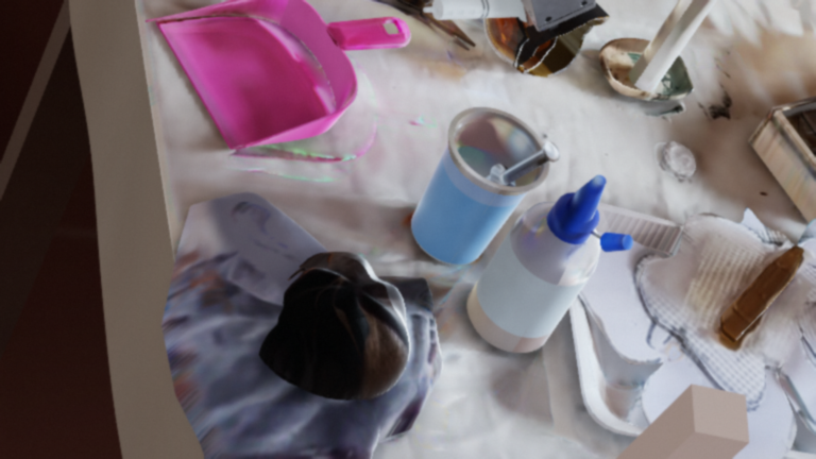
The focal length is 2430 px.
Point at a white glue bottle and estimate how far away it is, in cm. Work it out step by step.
Position in the image: (546, 278)
Endpoints: (495, 253), (570, 305)
Span in pixels = sqrt((570 - 495)**2 + (305 - 253)**2) = 91 px
True span ~ 6.1 cm
Depth = focal length * true span / span in pixels = 2430 * 6.1 / 91 = 162.9 cm
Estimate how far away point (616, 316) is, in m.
1.69
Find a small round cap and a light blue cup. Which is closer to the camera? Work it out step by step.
Small round cap: pixel (685, 160), depth ~ 185.2 cm
Light blue cup: pixel (457, 196), depth ~ 164.1 cm
Depths: 164.1 < 185.2
Answer: light blue cup
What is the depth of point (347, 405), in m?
1.55
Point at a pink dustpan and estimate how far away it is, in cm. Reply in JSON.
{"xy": [243, 89], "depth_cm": 172.2}
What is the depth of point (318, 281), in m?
1.53
